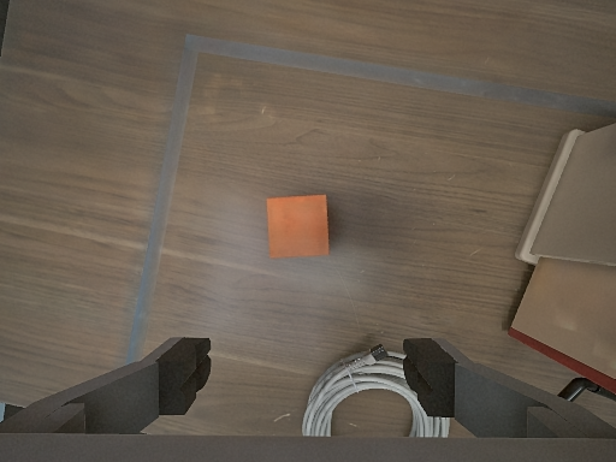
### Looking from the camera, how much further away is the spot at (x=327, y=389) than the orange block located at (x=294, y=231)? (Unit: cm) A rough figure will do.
3 centimeters

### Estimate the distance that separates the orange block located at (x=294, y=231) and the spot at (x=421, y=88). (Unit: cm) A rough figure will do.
22 centimeters

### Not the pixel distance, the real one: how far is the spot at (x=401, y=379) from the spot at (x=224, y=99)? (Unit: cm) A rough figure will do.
37 centimeters

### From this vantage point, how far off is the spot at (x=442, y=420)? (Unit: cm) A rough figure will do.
21 centimeters

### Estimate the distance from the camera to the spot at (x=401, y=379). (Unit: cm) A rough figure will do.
22 centimeters

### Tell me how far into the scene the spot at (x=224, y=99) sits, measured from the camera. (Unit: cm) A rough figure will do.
23 centimeters

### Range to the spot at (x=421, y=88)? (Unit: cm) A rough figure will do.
23 centimeters

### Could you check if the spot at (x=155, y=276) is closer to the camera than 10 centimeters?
No

